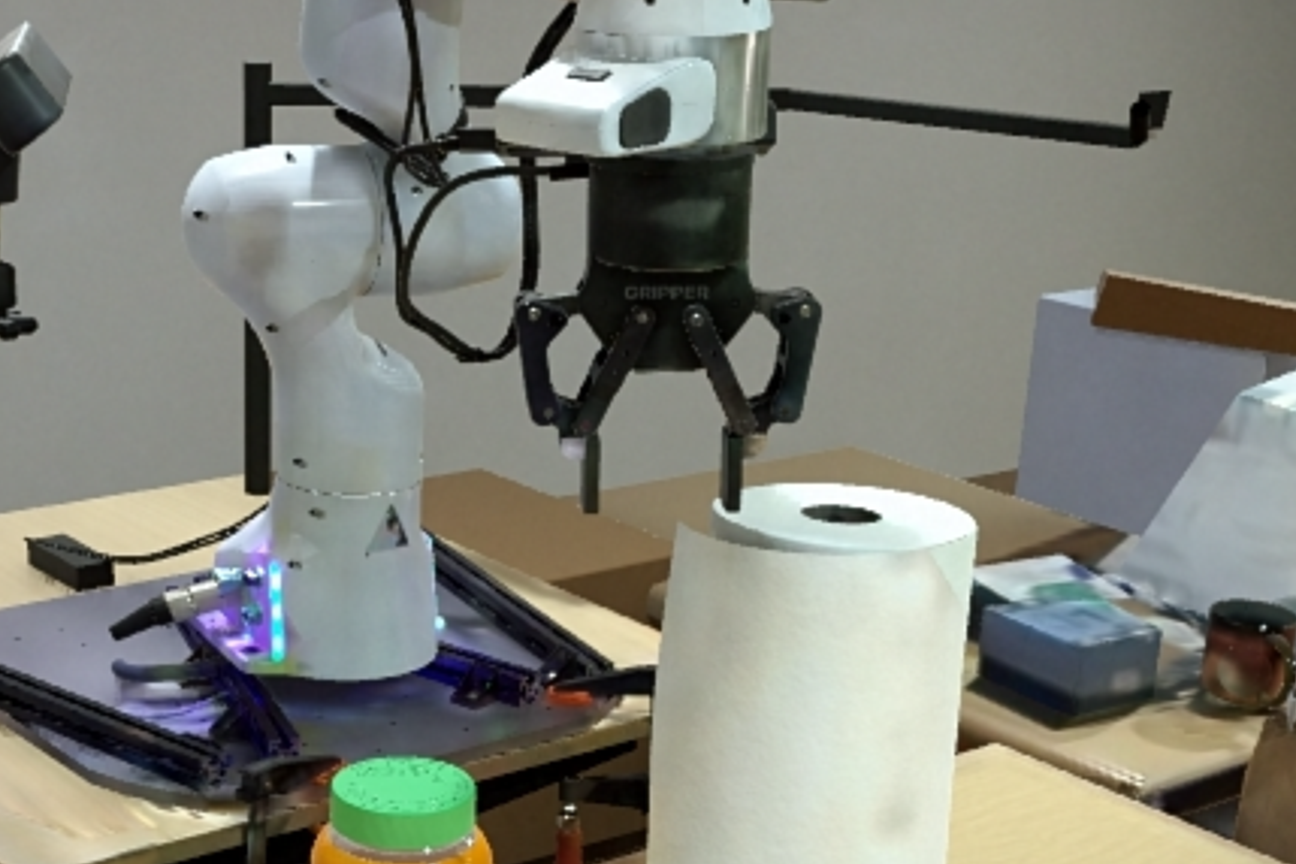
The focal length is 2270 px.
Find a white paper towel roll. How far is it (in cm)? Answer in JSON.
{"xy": [862, 750], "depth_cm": 113.1}
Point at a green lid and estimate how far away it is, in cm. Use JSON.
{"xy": [385, 796], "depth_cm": 107.8}
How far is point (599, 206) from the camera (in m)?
1.019
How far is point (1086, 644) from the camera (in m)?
2.544
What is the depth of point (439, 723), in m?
1.740
